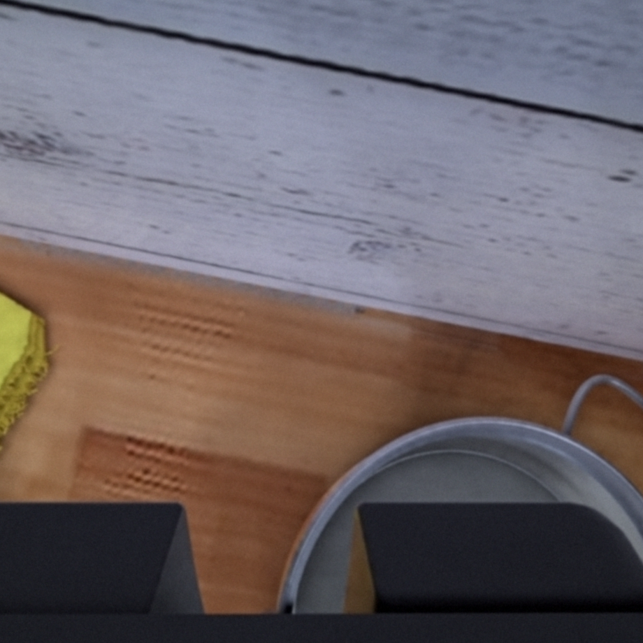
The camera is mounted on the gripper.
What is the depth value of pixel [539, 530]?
That's 0.048 metres.
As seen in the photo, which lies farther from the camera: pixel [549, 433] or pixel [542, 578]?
Farther: pixel [549, 433]
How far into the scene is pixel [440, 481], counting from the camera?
Somewhere near 0.179 metres.
